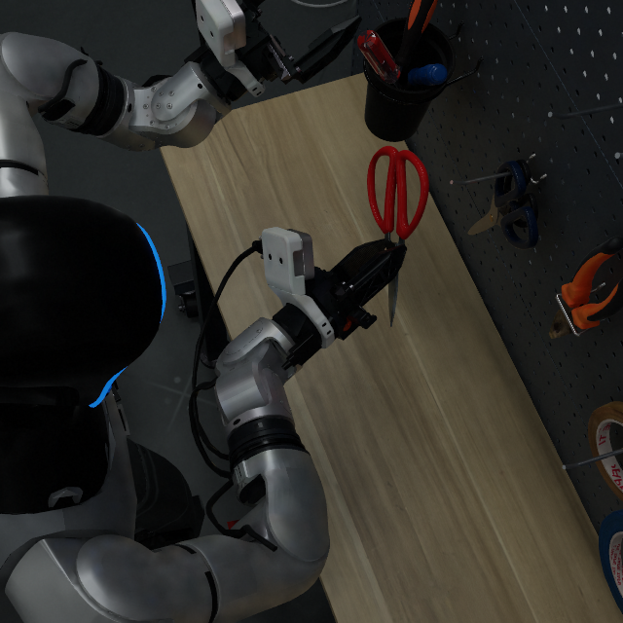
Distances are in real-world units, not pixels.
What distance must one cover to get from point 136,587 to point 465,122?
694mm

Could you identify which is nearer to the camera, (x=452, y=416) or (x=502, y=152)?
(x=502, y=152)

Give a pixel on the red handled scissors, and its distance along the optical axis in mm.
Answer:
(394, 166), 1020 mm

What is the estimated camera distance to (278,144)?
4.590ft

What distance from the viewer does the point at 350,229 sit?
1343mm

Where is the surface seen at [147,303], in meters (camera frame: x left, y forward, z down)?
(0.093, 0.615, -0.005)

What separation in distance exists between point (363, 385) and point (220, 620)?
1.698ft

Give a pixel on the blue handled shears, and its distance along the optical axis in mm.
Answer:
(522, 244), 1051 mm

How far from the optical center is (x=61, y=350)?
0.589m

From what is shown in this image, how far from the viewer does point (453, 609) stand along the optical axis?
3.719 feet

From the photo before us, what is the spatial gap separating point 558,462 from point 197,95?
22.45 inches

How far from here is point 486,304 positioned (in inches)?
51.51

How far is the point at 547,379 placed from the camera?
3.895ft

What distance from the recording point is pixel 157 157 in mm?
2140

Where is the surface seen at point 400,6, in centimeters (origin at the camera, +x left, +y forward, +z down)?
(-10.6, 129.3, -36.2)

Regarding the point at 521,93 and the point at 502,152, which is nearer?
the point at 521,93

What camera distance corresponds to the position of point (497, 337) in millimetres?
1281

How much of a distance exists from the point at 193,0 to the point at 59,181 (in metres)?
1.129

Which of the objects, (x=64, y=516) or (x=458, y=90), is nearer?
(x=64, y=516)
